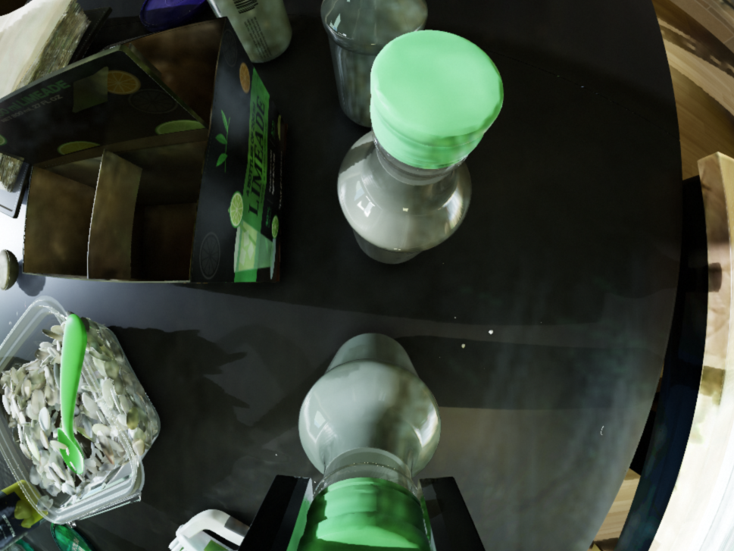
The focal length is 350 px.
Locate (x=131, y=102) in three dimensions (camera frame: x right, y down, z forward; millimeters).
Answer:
(-73, -53, 80)

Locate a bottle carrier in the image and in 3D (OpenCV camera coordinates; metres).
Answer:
[183, 129], at (-0.066, -0.052, 0.104)

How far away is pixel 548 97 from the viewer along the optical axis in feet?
0.73

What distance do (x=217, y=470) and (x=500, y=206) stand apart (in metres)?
0.28

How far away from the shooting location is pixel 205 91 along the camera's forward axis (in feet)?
0.56

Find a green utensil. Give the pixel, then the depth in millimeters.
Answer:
(70, 359), 144 millimeters

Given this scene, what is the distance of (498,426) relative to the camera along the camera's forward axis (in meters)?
0.21

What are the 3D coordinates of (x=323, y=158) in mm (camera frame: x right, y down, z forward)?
(-30, -79, 222)

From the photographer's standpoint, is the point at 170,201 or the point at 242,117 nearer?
the point at 242,117

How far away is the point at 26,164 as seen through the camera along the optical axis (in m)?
0.19

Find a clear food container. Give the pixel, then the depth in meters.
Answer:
[52,315], 0.168 meters

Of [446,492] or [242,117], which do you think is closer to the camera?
[446,492]

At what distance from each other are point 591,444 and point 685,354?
0.14 m

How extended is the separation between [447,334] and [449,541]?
0.591 ft

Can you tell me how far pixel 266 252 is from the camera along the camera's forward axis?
193 mm

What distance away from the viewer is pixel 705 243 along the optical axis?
0.672 ft

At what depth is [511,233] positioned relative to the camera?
0.717ft

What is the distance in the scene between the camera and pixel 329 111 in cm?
22.3

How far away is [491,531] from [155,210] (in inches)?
14.12
